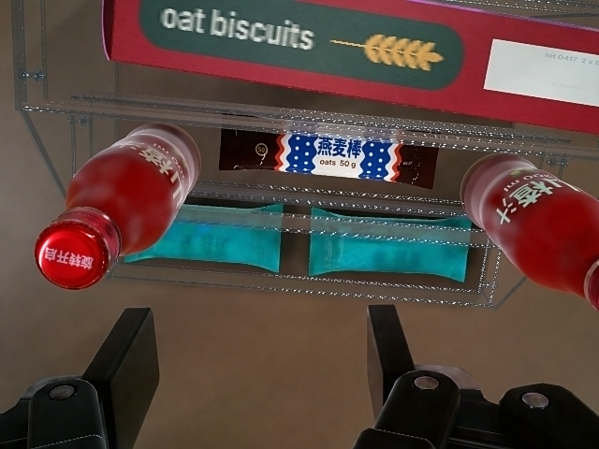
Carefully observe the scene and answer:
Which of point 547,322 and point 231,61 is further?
point 547,322

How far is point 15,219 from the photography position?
1.665 ft

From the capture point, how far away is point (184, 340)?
541 mm

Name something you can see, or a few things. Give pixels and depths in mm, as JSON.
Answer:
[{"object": "red bottle", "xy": [154, 152], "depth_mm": 325}]

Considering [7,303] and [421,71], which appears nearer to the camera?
[421,71]

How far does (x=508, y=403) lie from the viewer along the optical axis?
11.2 cm

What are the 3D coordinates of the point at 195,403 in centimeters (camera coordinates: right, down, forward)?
(-9.2, 15.7, 55.9)

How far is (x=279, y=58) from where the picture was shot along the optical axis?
24.7 cm

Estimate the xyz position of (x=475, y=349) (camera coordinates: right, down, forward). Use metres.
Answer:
(0.152, 0.107, 0.547)

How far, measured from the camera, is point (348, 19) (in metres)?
0.24

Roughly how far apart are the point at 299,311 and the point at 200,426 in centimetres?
14.2

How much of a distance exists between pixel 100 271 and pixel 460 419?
165 mm

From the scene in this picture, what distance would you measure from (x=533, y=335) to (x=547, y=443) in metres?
0.47

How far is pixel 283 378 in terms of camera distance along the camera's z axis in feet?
1.81

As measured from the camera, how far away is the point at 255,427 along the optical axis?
0.57 metres

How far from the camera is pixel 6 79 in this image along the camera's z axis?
47.6 centimetres

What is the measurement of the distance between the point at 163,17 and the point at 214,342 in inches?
13.79

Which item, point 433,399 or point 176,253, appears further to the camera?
point 176,253
